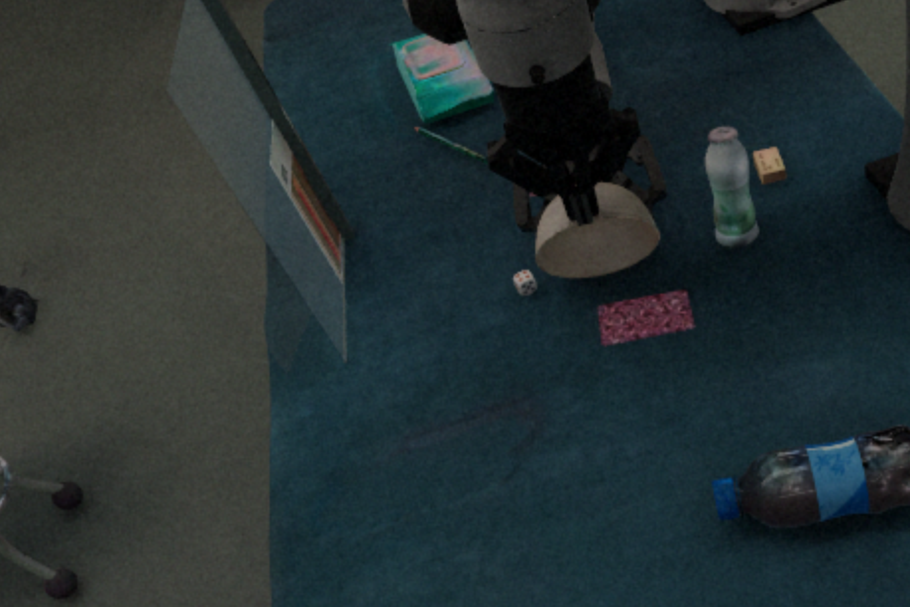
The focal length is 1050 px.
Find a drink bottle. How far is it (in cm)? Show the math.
Position in the image: (873, 486)
Endpoints: (825, 444), (839, 515)
Size in pixels = sqrt((839 - 825)^2 + (515 - 444)^2) = 72 px
Actual size: about 5.1 cm
Distance = focal length * actual size / size in pixels = 1050 * 5.1 / 72 = 74.4 cm
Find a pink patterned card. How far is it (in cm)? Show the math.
Position in the image: (615, 316)
Endpoints: (599, 326), (691, 307)
Size in pixels = sqrt((691 - 599)^2 + (326 - 307)^2) = 94 px
Actual size: about 8.6 cm
Distance = focal length * actual size / size in pixels = 1050 * 8.6 / 94 = 96.1 cm
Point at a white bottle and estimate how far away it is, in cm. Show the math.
Position in the image: (736, 191)
Endpoints: (721, 126), (739, 245)
Size in pixels = sqrt((739 - 721)^2 + (245 - 126)^2) = 120 px
Actual size: about 11.5 cm
Distance = focal length * actual size / size in pixels = 1050 * 11.5 / 120 = 100.6 cm
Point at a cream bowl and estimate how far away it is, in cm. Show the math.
Position in the image: (623, 244)
Endpoints: (535, 251), (649, 213)
Size in pixels = sqrt((649 - 535)^2 + (251 - 213)^2) = 120 px
Actual size: about 10.7 cm
Distance = focal length * actual size / size in pixels = 1050 * 10.7 / 120 = 93.6 cm
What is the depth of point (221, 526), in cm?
189.4
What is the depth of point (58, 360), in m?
2.348
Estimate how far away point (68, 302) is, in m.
2.498
